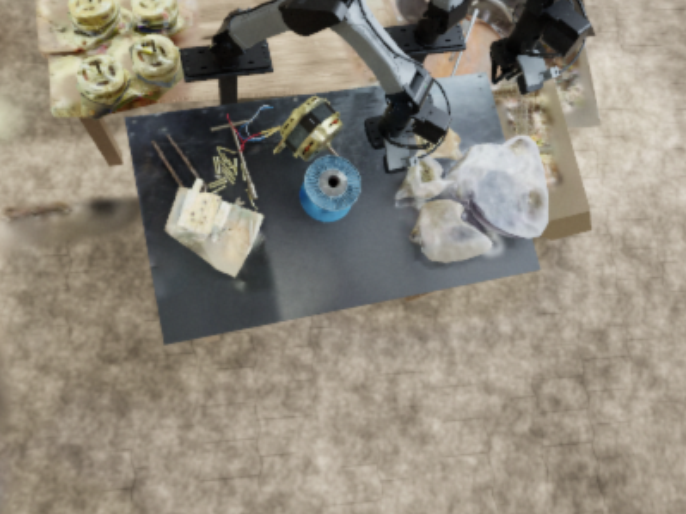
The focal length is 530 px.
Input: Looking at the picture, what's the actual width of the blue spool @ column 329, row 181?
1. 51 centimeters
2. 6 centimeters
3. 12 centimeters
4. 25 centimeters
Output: 3
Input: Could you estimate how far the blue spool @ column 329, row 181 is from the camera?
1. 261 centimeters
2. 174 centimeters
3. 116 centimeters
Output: 3
